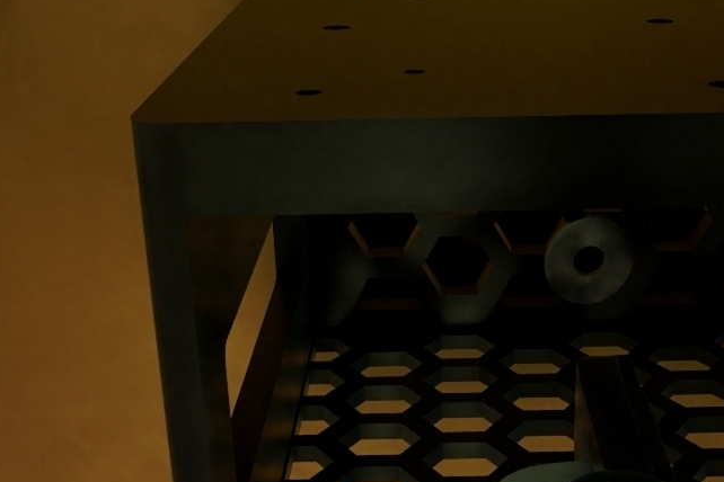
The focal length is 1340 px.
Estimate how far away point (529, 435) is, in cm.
24.9
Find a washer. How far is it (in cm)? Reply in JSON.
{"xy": [559, 269], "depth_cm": 28.2}
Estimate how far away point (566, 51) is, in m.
0.179
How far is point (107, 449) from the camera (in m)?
0.309
